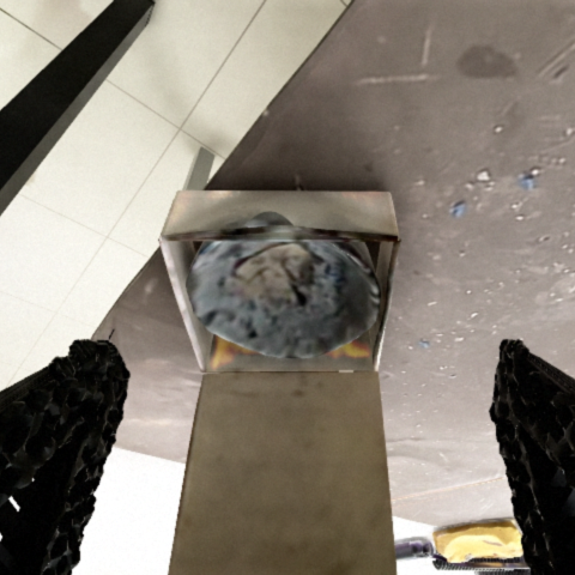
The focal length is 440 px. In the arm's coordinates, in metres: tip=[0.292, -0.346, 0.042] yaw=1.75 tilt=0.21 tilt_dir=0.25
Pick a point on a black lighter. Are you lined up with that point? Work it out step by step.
Black lighter: pixel (410, 551)
Spot straight below the gripper: (310, 268)
Error right in the image: about 0.076 m
Error up in the image: about -0.316 m
Image right, in the arm's axes = (cos(yaw), sin(yaw)) = (cos(1.75), sin(1.75)) = (-0.178, 0.984)
Image up, in the arm's axes = (-sin(yaw), cos(yaw)) = (-0.984, -0.178)
Move = error right * image right + error up * image up = 0.076 * (-0.178, 0.984) + (-0.316) * (-0.984, -0.178) = (0.297, 0.131) m
New position = tip + move = (0.292, -0.346) + (0.297, 0.131) = (0.589, -0.215) m
Length of the move = sqrt(0.297^2 + 0.131^2) = 0.325 m
Lined up (within 0.02 m)? 0.325 >= 0.02, so no
